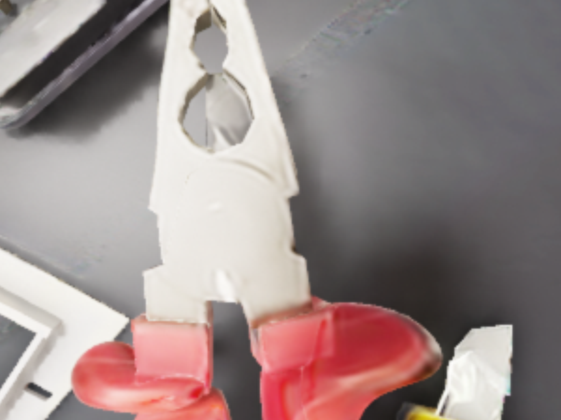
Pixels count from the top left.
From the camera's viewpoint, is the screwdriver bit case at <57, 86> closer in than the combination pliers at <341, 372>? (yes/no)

No.

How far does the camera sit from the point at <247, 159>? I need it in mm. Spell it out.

One hundred millimetres.

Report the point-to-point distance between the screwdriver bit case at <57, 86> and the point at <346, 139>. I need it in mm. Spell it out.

Ninety-one millimetres.

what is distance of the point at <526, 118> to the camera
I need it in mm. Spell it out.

One hundred eighty-five millimetres.

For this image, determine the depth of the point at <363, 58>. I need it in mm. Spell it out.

One hundred eighty-two millimetres.

